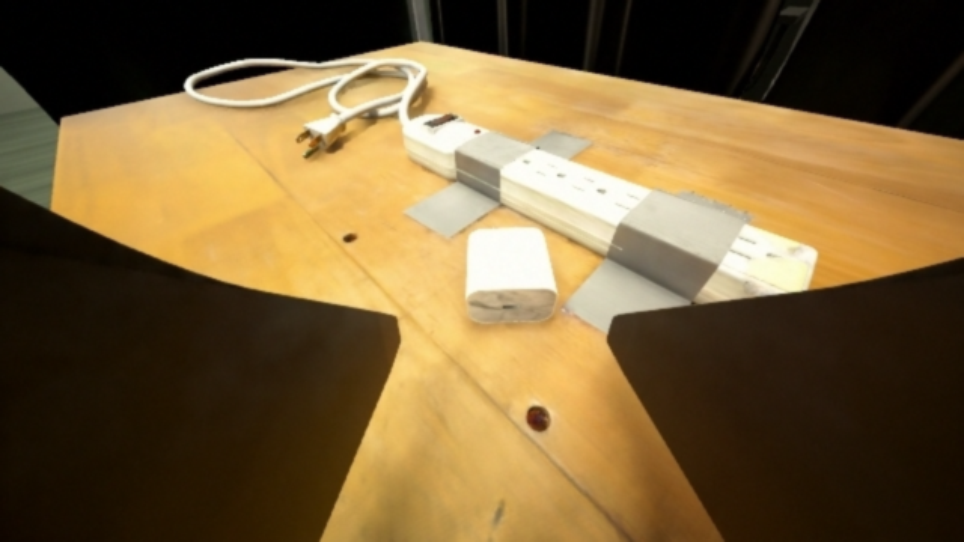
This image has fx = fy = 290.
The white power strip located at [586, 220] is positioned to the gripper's right.
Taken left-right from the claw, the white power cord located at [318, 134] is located 6.3 inches to the left.
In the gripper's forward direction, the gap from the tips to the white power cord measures 8.6 inches.
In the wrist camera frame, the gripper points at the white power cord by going up.
